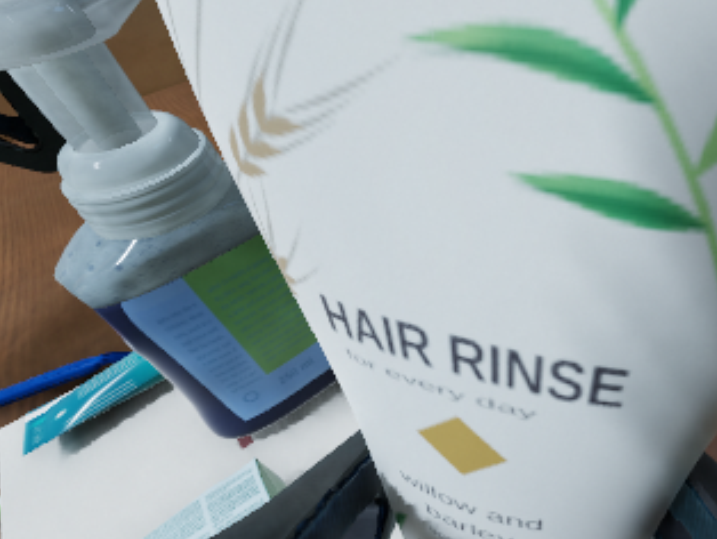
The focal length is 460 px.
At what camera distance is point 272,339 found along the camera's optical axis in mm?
202

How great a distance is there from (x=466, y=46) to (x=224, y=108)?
25 millimetres

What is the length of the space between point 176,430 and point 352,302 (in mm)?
228

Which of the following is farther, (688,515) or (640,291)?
(688,515)

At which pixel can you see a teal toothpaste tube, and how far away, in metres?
(144,373), 0.267 metres

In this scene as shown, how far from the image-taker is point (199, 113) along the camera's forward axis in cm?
81.6

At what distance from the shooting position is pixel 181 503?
22.3 cm

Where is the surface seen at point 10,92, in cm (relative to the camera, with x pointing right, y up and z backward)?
(-14.2, 7.8, -27.5)

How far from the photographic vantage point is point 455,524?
0.063 metres

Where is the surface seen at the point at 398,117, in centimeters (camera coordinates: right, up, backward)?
(0.4, 1.1, -3.5)

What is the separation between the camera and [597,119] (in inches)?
1.05

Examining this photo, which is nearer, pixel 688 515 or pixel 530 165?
pixel 530 165

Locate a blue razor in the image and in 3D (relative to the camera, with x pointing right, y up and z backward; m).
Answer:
(55, 375), at (-0.205, -0.082, -0.435)

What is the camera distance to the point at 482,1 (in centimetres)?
2.8

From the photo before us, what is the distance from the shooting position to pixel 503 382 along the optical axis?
0.043 meters

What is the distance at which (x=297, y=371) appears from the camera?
0.219 m

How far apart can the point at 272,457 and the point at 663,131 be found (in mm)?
223

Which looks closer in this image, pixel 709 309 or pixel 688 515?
pixel 709 309
